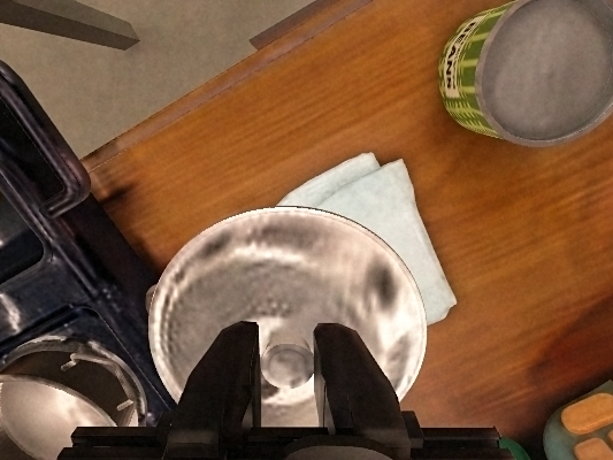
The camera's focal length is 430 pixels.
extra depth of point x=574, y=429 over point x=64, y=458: 0.180m
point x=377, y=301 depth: 0.140m
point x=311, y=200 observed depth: 0.249m
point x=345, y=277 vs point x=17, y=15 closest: Point x=345, y=277
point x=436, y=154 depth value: 0.246m
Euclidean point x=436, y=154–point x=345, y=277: 0.137m
